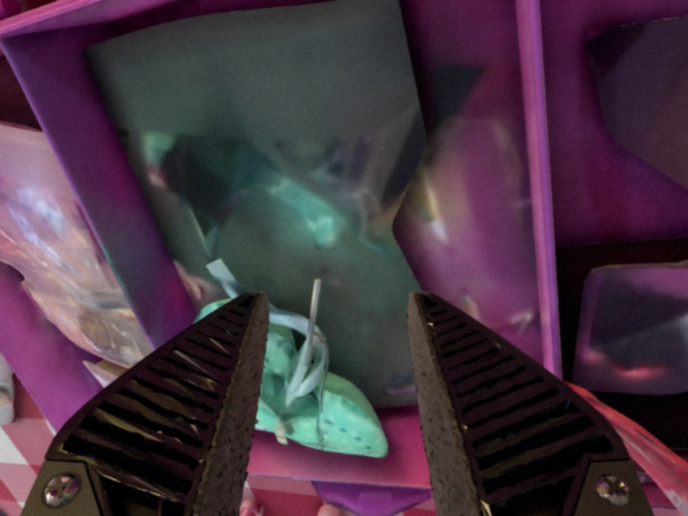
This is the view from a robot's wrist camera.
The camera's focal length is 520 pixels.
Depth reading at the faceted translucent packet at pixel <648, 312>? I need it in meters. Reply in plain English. Roughly 0.135 m.
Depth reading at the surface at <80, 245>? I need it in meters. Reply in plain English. Roughly 0.177 m.
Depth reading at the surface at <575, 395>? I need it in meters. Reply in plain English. Roughly 0.091 m.
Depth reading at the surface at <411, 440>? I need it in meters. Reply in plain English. Roughly 0.197 m.
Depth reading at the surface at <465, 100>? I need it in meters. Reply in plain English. Roughly 0.155 m.
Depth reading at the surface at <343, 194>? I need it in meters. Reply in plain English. Roughly 0.163 m.
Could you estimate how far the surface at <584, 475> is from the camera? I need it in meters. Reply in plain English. Looks like 0.081 m.
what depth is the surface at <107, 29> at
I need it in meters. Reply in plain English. Close to 0.173 m.
